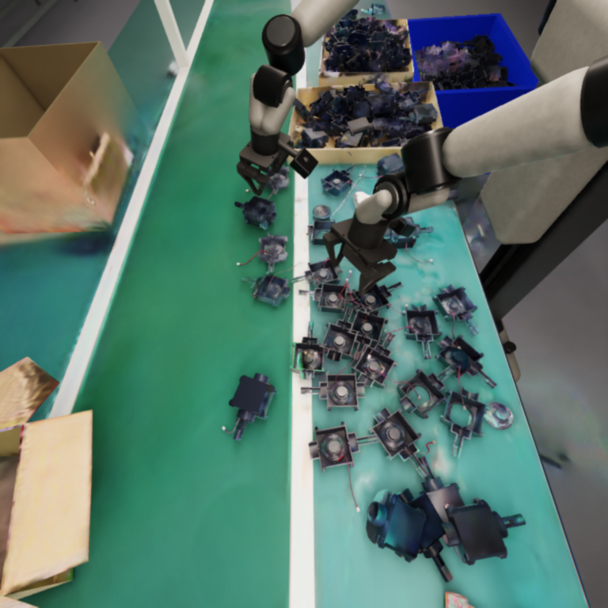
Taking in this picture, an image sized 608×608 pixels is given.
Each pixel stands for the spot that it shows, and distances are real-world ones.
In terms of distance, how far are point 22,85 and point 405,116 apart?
115.8 centimetres

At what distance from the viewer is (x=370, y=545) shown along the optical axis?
484 millimetres

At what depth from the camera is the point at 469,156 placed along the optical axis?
0.311m

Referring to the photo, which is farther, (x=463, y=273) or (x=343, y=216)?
(x=343, y=216)

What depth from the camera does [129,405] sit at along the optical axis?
620 mm

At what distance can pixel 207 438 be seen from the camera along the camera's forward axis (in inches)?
22.79

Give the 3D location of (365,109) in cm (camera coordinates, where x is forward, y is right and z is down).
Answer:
(90.2, 17.7, -56.0)

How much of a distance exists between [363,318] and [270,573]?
0.462m

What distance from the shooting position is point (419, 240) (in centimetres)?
76.8

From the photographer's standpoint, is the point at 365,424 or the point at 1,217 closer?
the point at 365,424

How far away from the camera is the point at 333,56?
1.111m

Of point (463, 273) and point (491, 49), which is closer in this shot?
point (463, 273)

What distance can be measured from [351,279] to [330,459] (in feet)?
1.254

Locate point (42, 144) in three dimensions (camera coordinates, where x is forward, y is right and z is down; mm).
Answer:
(661, -552, -337)

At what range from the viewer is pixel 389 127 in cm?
93.8

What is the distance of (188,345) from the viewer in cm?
67.5

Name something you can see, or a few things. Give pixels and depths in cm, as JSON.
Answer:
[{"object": "open black housing", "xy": [326, 294], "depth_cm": 70.2}, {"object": "dark housing", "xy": [386, 518], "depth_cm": 44.7}, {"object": "empty black housing", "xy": [469, 402], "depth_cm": 56.2}, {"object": "piled housing", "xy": [380, 58], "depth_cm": 109.8}]

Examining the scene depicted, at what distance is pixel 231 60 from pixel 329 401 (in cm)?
143.5
